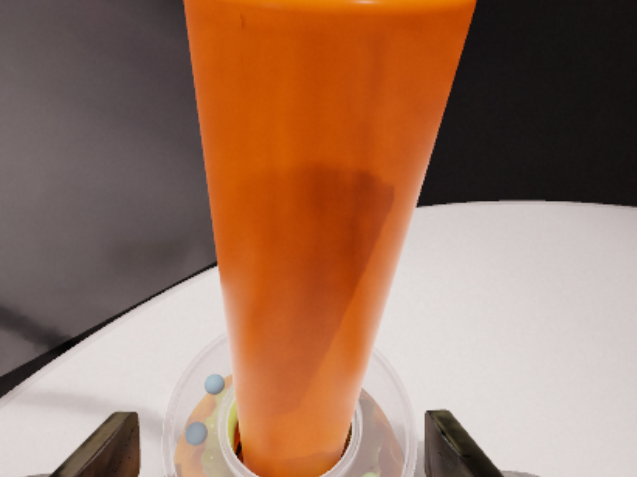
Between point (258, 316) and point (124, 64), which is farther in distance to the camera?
point (124, 64)

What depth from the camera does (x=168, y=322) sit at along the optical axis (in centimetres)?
24.8

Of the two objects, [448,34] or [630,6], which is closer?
[448,34]

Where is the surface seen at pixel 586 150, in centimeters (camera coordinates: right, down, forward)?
(55.8, -18.0, 86.6)

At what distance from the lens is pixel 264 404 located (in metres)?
0.09

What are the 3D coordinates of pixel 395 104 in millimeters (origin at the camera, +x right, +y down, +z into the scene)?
(9, -16, 50)

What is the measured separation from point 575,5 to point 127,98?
1.25 metres

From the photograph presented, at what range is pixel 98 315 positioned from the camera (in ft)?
5.14

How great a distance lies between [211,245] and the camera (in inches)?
74.41

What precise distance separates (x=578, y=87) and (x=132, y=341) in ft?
3.10

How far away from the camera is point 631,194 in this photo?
0.84 metres

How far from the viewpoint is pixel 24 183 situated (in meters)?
1.18

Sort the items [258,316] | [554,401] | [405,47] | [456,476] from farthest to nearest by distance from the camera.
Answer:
1. [554,401]
2. [456,476]
3. [258,316]
4. [405,47]

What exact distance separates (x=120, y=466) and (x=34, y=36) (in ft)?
4.46

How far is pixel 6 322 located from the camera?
1.30m

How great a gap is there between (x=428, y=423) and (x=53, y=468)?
0.18 meters

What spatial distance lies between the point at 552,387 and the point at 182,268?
5.807 ft

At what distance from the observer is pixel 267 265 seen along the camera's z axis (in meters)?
0.06

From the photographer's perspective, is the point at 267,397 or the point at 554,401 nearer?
the point at 267,397

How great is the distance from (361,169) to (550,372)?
0.783 ft

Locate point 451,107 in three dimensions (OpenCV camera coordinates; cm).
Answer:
(33.1, -32.6, 102.4)

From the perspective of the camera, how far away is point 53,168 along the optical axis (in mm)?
1223

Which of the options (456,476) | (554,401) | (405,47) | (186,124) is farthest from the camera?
(186,124)
